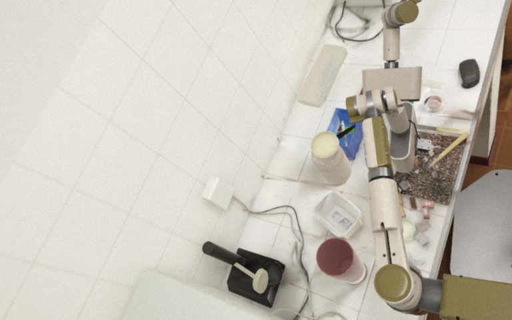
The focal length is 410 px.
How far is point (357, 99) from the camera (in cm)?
84.7
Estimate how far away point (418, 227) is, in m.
1.11
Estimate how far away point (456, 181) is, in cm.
113.3
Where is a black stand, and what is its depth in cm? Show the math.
Position in the image: (252, 273)
Edge pixels: (231, 291), (247, 250)
Span in pixels = sqrt((247 - 231)^2 + (291 - 250)^2) = 44 px
True span: about 14.2 cm
Distance from the camera = focal length * true span / span in pixels = 410 * 14.2 / 44 = 132.3 cm
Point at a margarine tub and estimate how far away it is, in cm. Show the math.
Position in the image: (326, 211)
Edge pixels: (321, 199), (357, 230)
Span in pixels = sqrt((357 - 321)^2 + (230 - 199)^2) = 48 px
True span: about 13.7 cm
Distance from the camera = focal length * true span / span in pixels = 410 * 13.7 / 48 = 117.0 cm
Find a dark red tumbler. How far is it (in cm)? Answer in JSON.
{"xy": [341, 265], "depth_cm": 115.1}
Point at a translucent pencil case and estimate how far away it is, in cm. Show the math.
Position in the image: (311, 91)
Edge pixels: (306, 105), (337, 45)
Span in pixels = sqrt((337 - 306)^2 + (105 - 45)^2) = 68 px
True span: about 25.2 cm
Distance from the camera = focal length * true span / span in pixels = 410 * 25.2 / 68 = 151.9 cm
